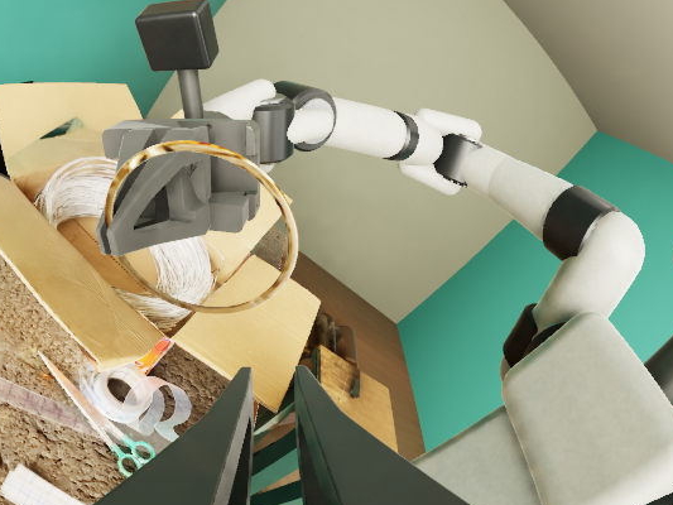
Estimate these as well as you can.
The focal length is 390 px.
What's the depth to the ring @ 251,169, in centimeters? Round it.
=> I'd say 14 cm.
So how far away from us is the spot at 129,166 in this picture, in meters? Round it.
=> Somewhere near 0.14 m.
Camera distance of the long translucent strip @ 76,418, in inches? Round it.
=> 12 in from the camera.
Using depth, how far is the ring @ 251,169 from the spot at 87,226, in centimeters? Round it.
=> 53 cm or so.
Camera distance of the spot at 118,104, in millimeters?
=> The depth is 561 mm.
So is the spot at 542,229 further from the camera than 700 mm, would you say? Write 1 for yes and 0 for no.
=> 0
